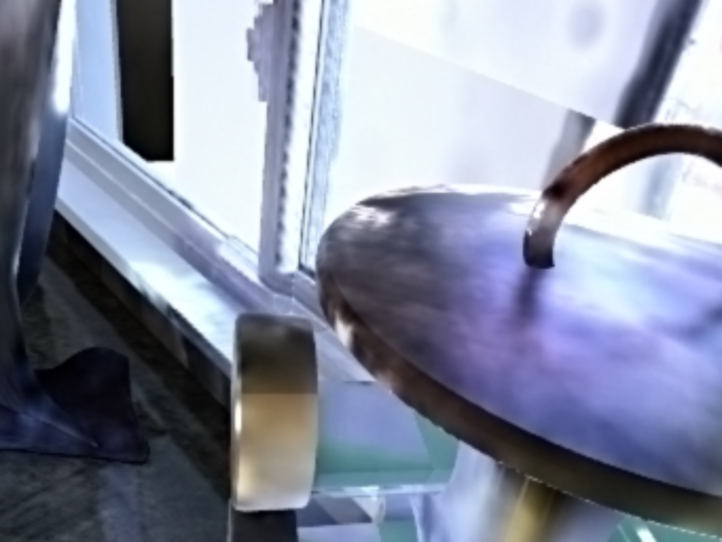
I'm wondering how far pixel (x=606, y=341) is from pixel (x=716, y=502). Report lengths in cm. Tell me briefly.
About 4.1 cm apart.
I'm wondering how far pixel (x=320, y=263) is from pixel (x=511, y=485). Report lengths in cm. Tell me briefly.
About 6.3 cm apart.
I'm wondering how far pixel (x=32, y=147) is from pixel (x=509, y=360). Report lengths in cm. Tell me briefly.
About 45.3 cm apart.
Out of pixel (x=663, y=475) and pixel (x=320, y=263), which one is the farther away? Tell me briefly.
It would be pixel (x=320, y=263).
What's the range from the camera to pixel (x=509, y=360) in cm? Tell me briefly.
11.5 cm from the camera.
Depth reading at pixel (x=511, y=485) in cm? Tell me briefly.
Looks like 12.3 cm.
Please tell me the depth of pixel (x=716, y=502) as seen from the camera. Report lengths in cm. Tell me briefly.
Roughly 8.8 cm.
